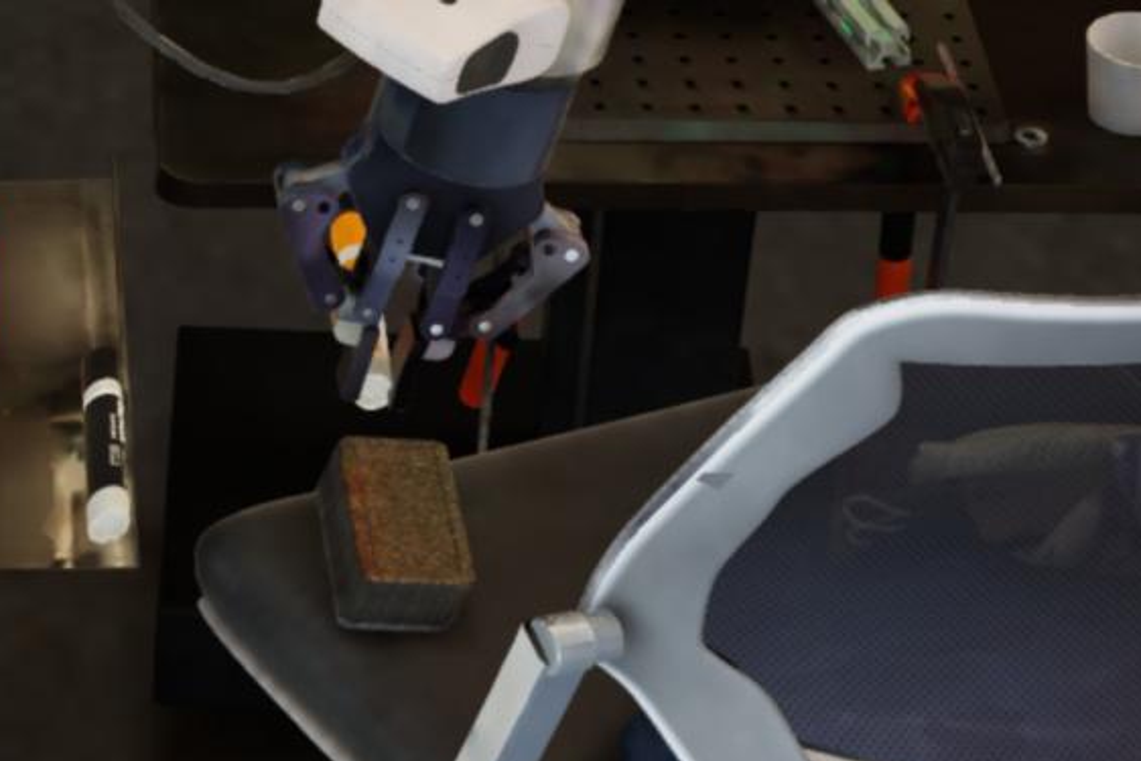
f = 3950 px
**Teleop here, how wide is the whiteboard eraser so I can set the jaws? Spell it out.**
Seven centimetres.

**Estimate depth: the whiteboard eraser. Spell it out.**
One hundred eighty-five centimetres.

**Distance of the black marker at column 110, row 498 relative to the whiteboard eraser at column 396, row 496? Spell it out.**
Twenty-five centimetres.

